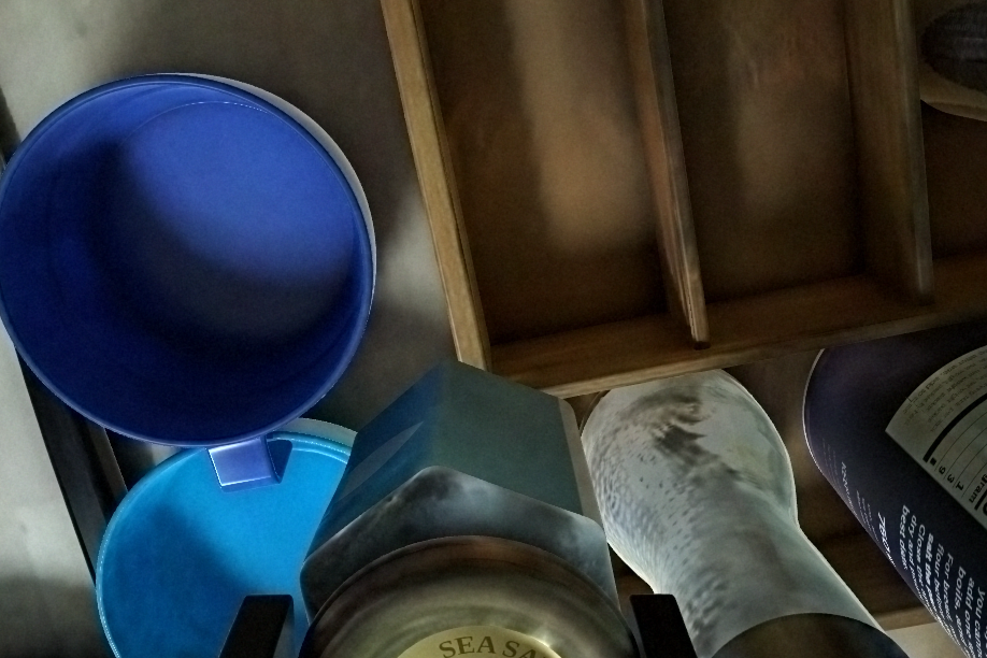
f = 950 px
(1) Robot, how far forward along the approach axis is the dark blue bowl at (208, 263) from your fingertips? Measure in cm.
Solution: About 17.3 centimeters
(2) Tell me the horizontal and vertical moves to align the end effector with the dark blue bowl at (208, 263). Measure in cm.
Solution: Left: 8.3 centimeters, up: 2.0 centimeters
